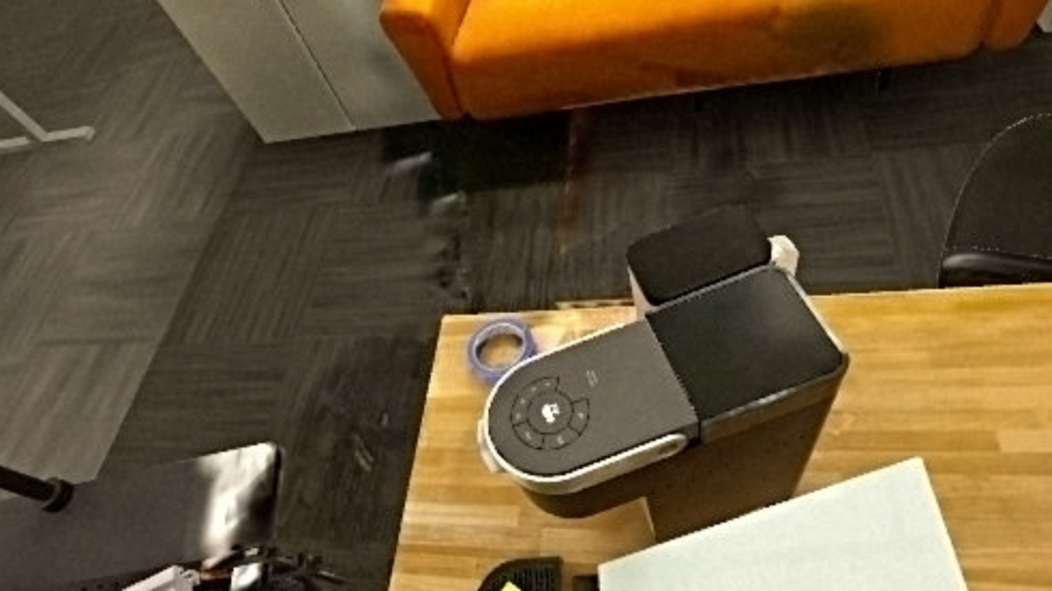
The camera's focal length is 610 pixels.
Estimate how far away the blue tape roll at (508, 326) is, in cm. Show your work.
True size ≈ 10.3 cm
Opposite edges: (471, 368), (526, 326)
Size in the image = √((526 - 471)² + (368 - 326)²) = 69 px
Distance from the camera = focal length × true size / size in the image = 610 × 10.3 / 69 = 91.1 cm
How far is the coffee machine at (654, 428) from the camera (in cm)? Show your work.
True size ≈ 27.9 cm
Opposite edges: (518, 483), (848, 351)
Size in the image = √((848 - 518)² + (483 - 351)²) = 355 px
Distance from the camera = focal length × true size / size in the image = 610 × 27.9 / 355 = 47.9 cm
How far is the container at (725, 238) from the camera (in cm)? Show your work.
True size ≈ 12.1 cm
Opposite edges: (634, 277), (760, 229)
Size in the image = √((760 - 634)² + (277 - 229)²) = 135 px
Distance from the camera = focal length × true size / size in the image = 610 × 12.1 / 135 = 54.7 cm
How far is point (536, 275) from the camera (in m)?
1.942
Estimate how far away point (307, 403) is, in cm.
191.2
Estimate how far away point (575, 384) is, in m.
0.518
